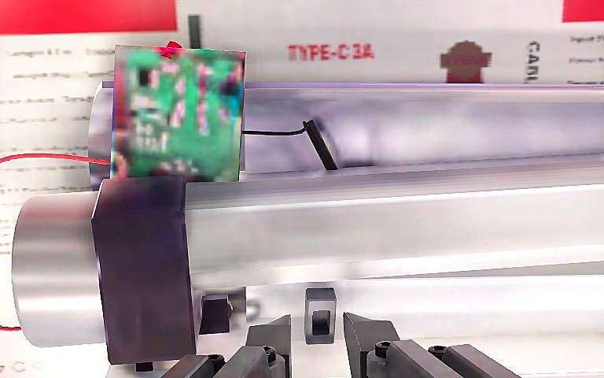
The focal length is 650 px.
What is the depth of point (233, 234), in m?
0.193
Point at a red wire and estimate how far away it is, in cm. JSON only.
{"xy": [51, 154], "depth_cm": 20.5}
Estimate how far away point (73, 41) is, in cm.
23.2
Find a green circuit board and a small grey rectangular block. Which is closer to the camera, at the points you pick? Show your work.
Green circuit board: pixel (166, 96), depth ≈ 20.2 cm
Small grey rectangular block: pixel (314, 302), depth ≈ 22.9 cm
Comparison: 20.2 < 22.9
Answer: green circuit board
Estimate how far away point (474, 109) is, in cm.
23.7
